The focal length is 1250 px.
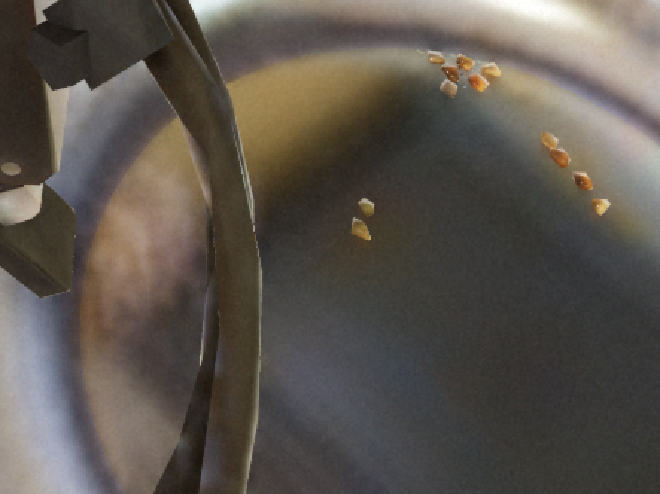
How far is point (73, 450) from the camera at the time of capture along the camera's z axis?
27.5 centimetres

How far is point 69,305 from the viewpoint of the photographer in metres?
0.29

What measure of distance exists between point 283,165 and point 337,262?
0.105 feet

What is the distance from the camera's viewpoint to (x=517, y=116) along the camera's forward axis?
1.177 ft

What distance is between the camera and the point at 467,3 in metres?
0.37

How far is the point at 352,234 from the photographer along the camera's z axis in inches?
12.74

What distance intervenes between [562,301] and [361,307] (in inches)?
2.11

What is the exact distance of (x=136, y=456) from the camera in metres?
0.28

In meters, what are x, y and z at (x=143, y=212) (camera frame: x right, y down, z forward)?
(-0.047, -0.009, 0.314)

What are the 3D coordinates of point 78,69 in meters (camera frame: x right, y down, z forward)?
(-0.019, -0.013, 0.092)

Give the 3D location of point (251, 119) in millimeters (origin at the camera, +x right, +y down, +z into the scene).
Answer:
(-21, -35, 338)

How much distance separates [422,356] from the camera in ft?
1.01

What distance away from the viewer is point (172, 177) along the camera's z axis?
32.2 centimetres

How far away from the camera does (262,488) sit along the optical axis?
0.919 feet

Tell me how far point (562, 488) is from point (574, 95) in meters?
0.12

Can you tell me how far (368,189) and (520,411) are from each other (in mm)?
70
